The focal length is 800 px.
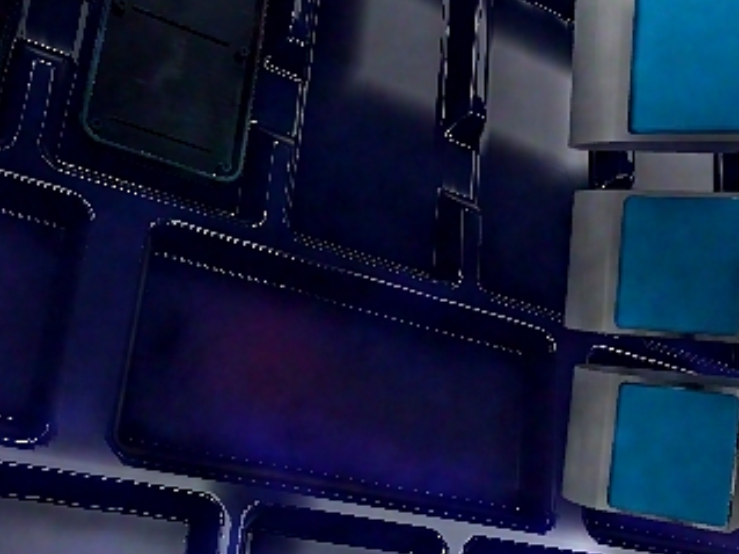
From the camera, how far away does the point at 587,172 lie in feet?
1.161

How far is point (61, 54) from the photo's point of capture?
0.775 ft

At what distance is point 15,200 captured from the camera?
21.5 cm

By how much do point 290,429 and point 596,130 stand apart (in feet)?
0.486

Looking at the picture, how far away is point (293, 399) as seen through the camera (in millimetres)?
252

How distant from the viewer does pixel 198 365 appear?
0.237 metres

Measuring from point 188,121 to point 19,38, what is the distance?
0.184ft

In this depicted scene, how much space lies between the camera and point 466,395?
290 mm

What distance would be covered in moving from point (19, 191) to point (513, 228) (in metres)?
0.188

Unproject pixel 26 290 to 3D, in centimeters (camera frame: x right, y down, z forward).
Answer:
(-9.7, 0.4, 21.5)

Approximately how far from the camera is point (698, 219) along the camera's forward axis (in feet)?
0.446

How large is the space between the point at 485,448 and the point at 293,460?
0.077 meters

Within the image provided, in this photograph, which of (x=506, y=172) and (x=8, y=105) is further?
(x=506, y=172)

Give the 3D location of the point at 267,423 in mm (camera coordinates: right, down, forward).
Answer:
(-32, 46, 245)

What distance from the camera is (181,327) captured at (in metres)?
0.238

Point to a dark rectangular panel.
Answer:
[165, 40]

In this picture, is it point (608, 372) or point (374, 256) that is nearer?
point (608, 372)
